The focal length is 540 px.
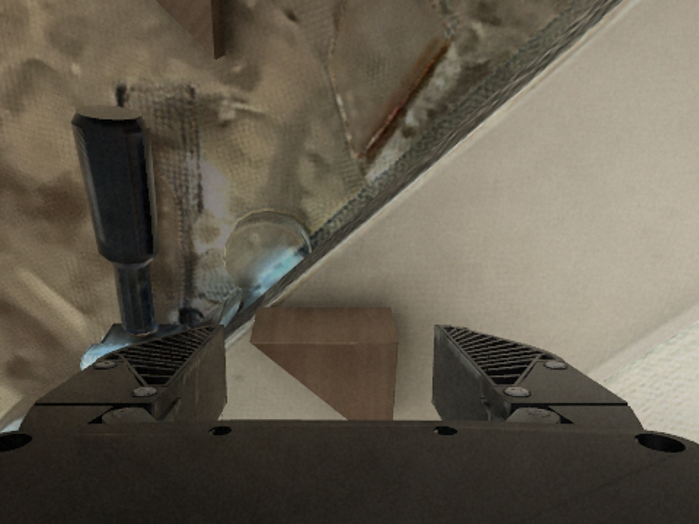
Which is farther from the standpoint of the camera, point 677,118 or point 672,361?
point 672,361

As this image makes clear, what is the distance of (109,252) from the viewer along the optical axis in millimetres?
220

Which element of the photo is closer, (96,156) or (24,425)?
(24,425)

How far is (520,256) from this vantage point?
19.8cm

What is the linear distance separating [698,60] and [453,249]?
9.4 cm

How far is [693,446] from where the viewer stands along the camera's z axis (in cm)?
5.7

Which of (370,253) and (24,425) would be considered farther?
(370,253)

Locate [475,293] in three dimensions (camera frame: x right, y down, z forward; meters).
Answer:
(0.047, 0.012, 0.204)

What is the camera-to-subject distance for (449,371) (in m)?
0.15

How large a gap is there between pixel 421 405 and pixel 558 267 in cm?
7.8

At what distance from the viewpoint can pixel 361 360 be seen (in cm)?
18.5

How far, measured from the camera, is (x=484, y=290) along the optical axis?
204 mm

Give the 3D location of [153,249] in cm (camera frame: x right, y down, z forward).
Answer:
(-8.3, -0.5, 22.7)

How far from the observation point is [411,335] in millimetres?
211

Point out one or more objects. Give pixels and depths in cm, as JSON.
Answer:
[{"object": "brown triangle", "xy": [357, 366], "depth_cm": 18.6}]

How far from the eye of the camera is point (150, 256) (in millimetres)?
226

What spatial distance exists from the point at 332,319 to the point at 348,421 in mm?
134

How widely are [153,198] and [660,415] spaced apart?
0.21m
